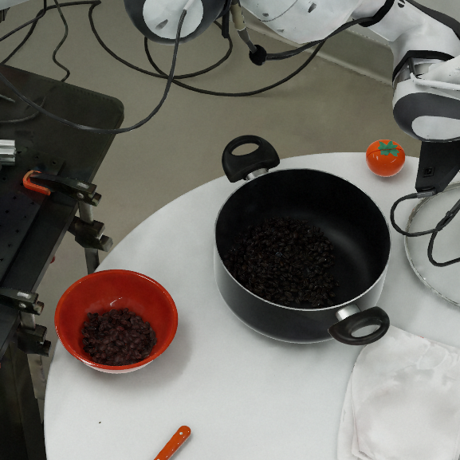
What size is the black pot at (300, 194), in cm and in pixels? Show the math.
True span ~ 24.9 cm
Edges: (213, 236), (392, 244)
Apparent span = sqrt((392 - 213)**2 + (244 - 236)**2) = 179 px
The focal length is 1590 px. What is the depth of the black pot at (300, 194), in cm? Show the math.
Distance = focal length * true span / apparent span = 1590 * 24.9 / 179 = 221.2 cm
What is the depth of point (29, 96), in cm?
227.2
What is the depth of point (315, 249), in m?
2.294
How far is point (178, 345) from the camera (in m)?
2.190
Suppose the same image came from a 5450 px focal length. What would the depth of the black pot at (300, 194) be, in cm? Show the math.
Distance = focal length * true span / apparent span = 5450 * 24.9 / 179 = 758.1 cm
